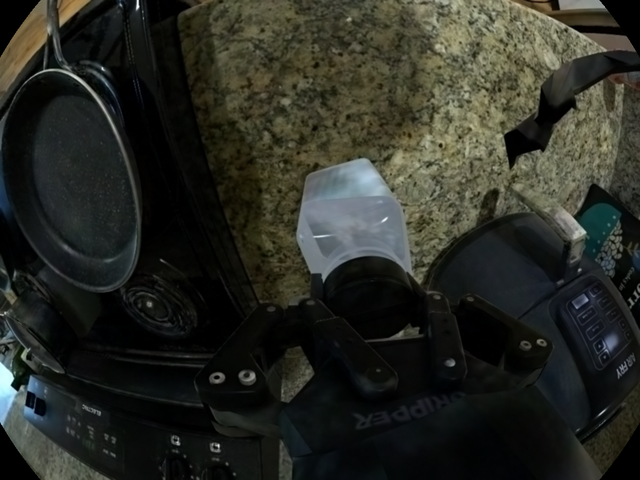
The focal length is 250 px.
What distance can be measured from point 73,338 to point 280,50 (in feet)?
2.26

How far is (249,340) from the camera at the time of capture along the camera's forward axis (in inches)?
3.44

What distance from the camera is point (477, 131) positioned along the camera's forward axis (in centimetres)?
26.1

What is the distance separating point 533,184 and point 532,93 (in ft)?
0.48

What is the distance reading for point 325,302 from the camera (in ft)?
0.42

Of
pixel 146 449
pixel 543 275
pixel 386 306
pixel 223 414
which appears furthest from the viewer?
pixel 146 449

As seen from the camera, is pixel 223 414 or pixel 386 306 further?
pixel 386 306

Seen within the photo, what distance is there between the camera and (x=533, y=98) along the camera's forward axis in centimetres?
22.7

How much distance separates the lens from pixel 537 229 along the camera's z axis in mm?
261

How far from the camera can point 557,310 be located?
172mm

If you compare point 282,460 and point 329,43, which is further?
point 282,460

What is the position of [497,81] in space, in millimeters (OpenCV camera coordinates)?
(225, -201, 222)

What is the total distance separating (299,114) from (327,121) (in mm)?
32

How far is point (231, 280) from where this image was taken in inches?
12.18

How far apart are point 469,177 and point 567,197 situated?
268 mm

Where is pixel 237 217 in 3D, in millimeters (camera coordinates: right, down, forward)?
(-106, -29, 314)

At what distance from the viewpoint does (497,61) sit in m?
0.21
